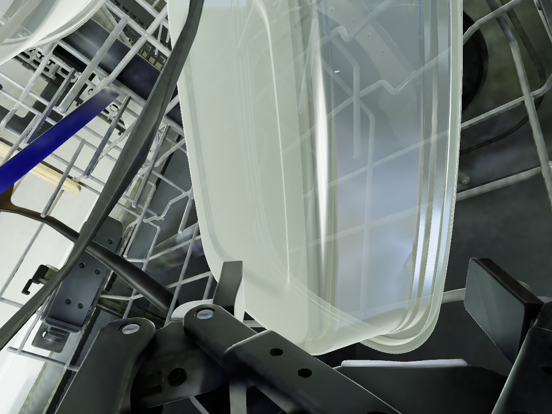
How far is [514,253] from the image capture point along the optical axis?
0.737 metres

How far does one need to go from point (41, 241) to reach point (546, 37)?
0.799 meters

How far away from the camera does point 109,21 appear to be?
12.34 inches

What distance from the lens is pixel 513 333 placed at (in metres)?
0.123

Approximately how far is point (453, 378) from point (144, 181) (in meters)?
0.280

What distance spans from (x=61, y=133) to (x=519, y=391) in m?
0.208

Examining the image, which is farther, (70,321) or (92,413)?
(70,321)

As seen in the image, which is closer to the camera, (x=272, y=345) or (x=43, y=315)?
(x=272, y=345)

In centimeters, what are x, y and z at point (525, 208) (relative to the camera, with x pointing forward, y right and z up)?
(76.9, 48.4, -0.3)

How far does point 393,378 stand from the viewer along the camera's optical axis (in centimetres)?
8.8

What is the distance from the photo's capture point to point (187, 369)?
0.105 metres

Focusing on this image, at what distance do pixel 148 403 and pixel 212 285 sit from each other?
0.554 meters

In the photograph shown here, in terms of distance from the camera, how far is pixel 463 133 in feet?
2.518

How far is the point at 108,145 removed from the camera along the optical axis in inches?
27.18

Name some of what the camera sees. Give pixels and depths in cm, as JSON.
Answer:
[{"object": "blue lid", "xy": [88, 111], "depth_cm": 21.5}, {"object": "black utensil", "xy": [131, 271], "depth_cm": 40.3}]

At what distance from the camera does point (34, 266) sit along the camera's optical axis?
556mm

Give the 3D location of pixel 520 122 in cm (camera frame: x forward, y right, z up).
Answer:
(69.4, 42.7, 14.7)

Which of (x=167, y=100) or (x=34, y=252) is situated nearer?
(x=167, y=100)
